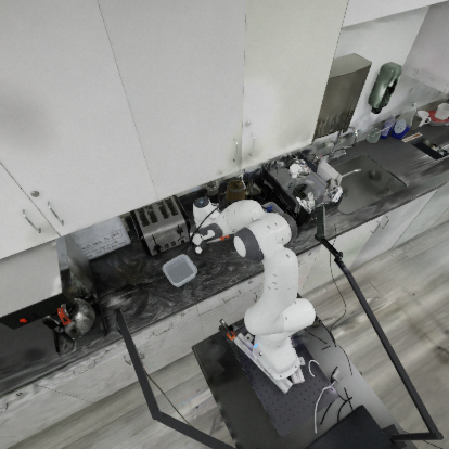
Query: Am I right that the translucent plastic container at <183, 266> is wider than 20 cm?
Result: No
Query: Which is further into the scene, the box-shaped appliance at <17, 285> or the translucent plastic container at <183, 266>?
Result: translucent plastic container
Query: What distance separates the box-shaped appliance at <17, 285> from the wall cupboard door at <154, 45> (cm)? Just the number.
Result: 91
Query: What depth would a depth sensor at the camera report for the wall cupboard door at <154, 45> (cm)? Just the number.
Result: 78
